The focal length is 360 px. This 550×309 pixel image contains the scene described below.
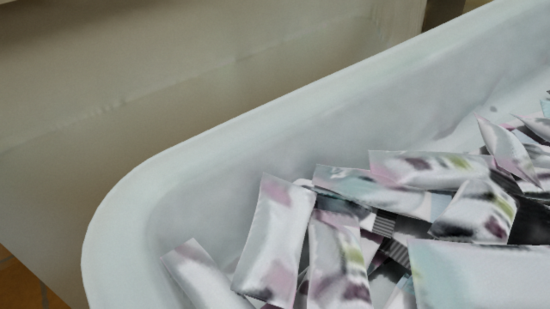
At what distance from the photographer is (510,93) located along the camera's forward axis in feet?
0.906

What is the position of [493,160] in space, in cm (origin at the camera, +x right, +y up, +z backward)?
(10.6, -0.3, -17.4)

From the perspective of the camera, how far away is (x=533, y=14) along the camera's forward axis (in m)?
0.252

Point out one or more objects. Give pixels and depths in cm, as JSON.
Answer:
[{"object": "flat rectangular packet", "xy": [258, 262], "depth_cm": 13.1}]

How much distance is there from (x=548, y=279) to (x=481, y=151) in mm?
100

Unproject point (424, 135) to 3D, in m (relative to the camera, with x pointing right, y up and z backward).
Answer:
(0.098, 0.013, -0.236)

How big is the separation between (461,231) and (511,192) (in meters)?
0.042

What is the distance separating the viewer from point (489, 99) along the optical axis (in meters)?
0.264

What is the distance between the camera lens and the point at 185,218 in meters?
0.160

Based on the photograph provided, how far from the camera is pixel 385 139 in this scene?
0.217m

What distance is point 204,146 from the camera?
0.164m

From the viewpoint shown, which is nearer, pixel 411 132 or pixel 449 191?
pixel 449 191

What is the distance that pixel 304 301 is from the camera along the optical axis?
0.152m

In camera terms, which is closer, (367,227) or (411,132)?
(367,227)

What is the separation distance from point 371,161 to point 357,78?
0.157 feet

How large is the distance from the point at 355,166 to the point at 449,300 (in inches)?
4.12

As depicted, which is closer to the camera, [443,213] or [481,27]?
[443,213]

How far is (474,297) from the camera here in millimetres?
114
